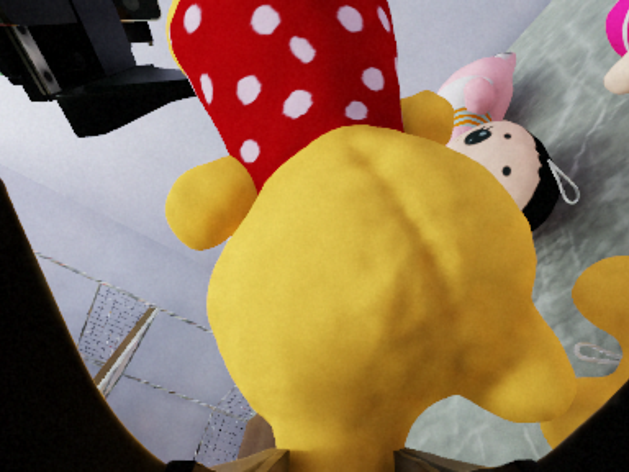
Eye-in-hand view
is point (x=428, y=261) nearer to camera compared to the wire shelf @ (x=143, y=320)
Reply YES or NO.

YES.

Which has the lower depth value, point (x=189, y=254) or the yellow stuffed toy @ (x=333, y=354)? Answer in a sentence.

The closer one is the yellow stuffed toy @ (x=333, y=354).

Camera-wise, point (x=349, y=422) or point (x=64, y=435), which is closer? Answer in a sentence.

Point (x=64, y=435) is closest.

